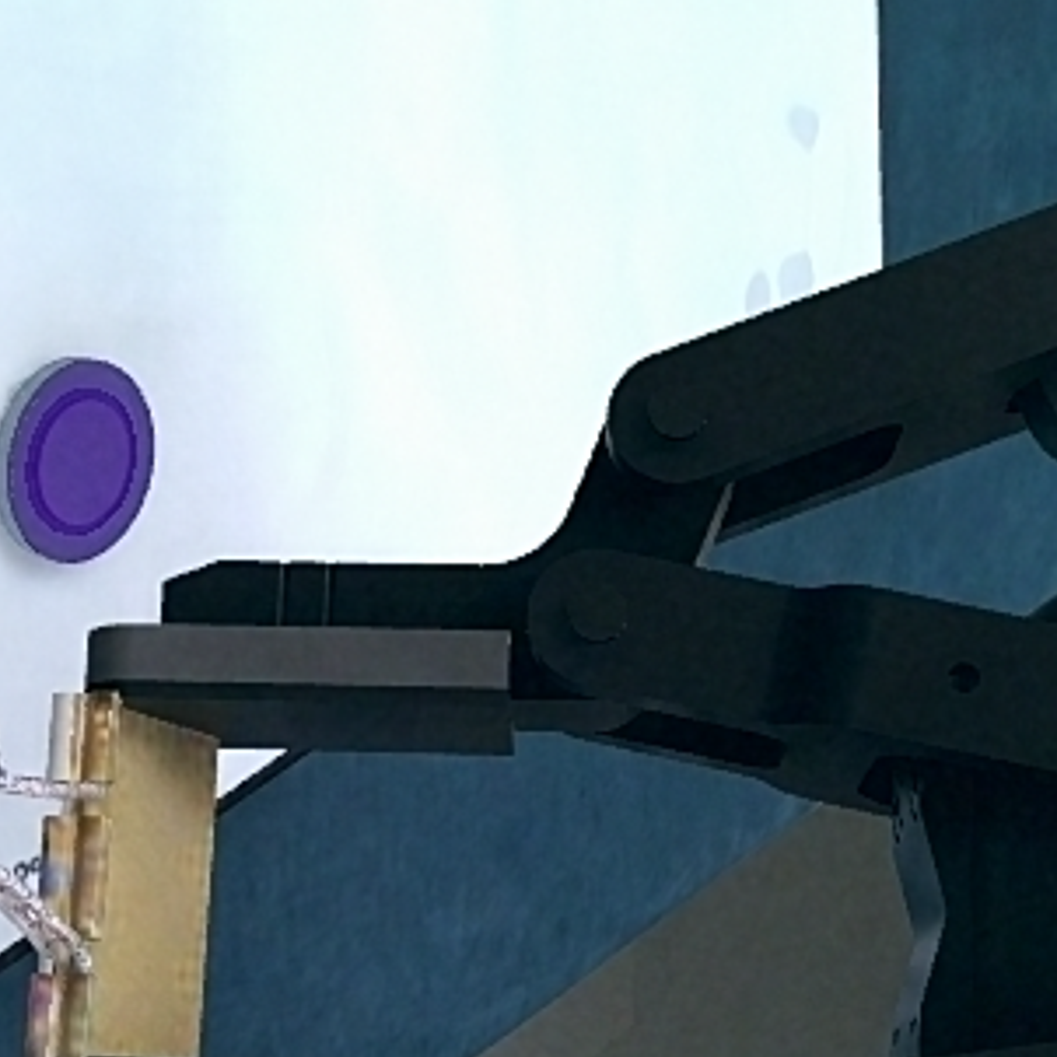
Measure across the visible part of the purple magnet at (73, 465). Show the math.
True size ≈ 3.1 cm
Endpoints: (73, 357), (73, 562)
Apparent size = 562 − 357 = 205 px
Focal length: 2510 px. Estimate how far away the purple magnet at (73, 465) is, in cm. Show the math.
Distance from the camera = focal length × true size ÷ apparent size = 2510 × 3.1 ÷ 205 = 38.0 cm
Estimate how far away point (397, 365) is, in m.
0.436
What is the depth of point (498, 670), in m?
0.214
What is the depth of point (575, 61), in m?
0.456
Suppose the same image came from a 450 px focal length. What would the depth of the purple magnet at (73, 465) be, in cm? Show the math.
Distance from the camera = focal length × true size ÷ apparent size = 450 × 3.1 ÷ 205 = 6.8 cm
